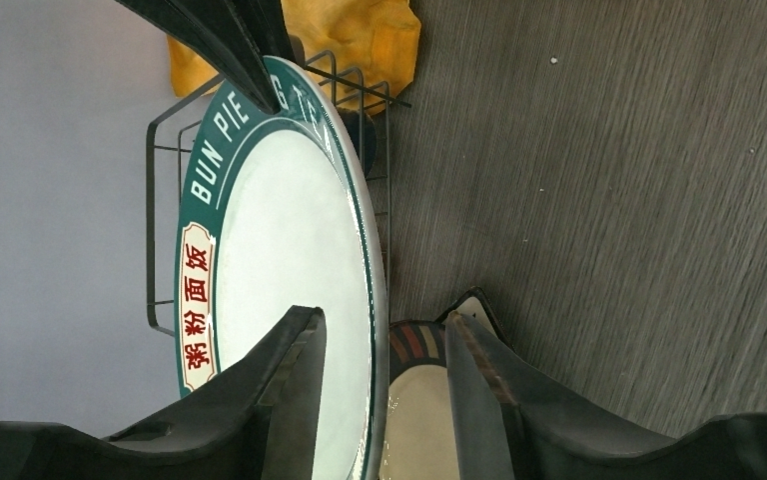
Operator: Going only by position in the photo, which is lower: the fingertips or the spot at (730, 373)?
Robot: The spot at (730, 373) is lower in the photo.
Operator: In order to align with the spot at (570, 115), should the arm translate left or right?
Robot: Aligning the TCP with the spot at (570, 115) requires a shift to the right.
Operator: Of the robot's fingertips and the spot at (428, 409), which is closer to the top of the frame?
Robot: The robot's fingertips are closer to the top edge than the spot at (428, 409).
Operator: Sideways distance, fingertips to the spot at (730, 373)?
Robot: Laterally, the spot at (730, 373) lies away from the gripper tips by 0.167 m to the right.
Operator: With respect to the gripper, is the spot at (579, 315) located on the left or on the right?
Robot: To grasp the spot at (579, 315), the jaws have to slide right.
